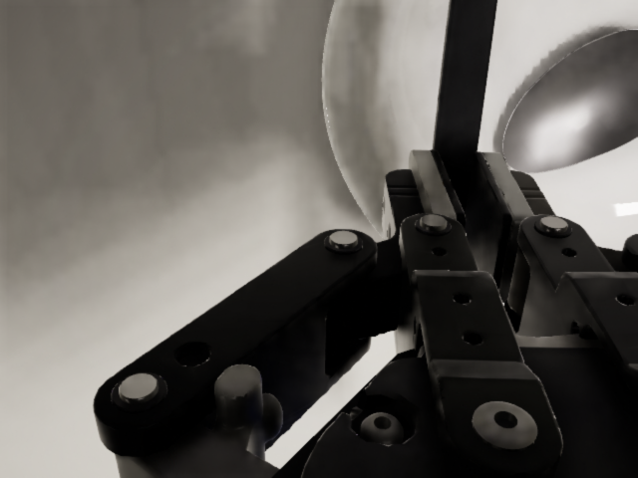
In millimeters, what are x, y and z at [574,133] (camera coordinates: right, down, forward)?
(93, -38, 231)

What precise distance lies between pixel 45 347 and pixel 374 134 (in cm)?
18.5

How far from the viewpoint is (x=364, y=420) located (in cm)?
8.1

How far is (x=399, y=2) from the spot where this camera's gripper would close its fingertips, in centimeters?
5.9

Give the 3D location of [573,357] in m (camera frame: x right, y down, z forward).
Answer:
(0.036, 0.017, 0.090)

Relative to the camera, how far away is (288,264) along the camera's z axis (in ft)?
0.365

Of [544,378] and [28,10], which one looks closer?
[544,378]

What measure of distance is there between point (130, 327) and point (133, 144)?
0.086 meters

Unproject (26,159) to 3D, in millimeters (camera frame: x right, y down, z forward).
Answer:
(-112, -30, 244)

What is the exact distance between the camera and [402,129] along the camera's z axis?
0.677 feet

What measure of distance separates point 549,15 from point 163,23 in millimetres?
131

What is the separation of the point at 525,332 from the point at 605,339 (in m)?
0.033

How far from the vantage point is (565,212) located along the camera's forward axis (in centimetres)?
24.6

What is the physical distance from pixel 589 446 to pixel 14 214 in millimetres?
240

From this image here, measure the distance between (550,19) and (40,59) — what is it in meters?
0.177

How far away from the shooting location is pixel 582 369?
8.7cm

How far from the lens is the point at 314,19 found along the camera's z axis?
218 mm

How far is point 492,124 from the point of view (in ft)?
0.755

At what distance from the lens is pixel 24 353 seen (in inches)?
11.41

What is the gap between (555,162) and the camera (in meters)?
0.233

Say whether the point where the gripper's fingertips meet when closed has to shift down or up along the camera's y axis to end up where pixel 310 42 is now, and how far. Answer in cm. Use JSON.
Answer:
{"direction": "up", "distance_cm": 5.5}

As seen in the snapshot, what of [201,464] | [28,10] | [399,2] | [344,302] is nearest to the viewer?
[201,464]

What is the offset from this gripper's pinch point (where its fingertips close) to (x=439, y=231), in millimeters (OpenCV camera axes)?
(-11, 12, -45)

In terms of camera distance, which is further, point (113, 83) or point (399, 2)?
point (113, 83)

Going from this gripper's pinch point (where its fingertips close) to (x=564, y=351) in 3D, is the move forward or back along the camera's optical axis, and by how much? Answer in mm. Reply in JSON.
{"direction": "back", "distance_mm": 75}

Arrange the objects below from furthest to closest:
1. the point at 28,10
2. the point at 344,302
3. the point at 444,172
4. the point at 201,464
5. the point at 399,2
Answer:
1. the point at 28,10
2. the point at 399,2
3. the point at 444,172
4. the point at 344,302
5. the point at 201,464

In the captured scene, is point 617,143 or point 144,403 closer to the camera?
point 144,403
